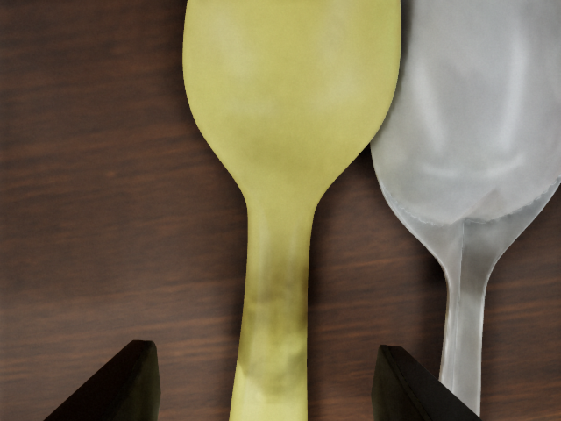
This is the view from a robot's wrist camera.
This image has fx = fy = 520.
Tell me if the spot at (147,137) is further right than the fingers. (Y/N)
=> N.
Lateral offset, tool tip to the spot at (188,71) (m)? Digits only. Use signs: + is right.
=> -0.012
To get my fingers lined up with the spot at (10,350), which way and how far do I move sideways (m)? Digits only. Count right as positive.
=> -0.057
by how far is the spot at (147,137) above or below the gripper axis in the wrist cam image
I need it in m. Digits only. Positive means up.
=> 0.040
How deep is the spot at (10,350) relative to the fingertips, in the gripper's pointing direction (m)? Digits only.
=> 0.017
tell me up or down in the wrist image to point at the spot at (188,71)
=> up
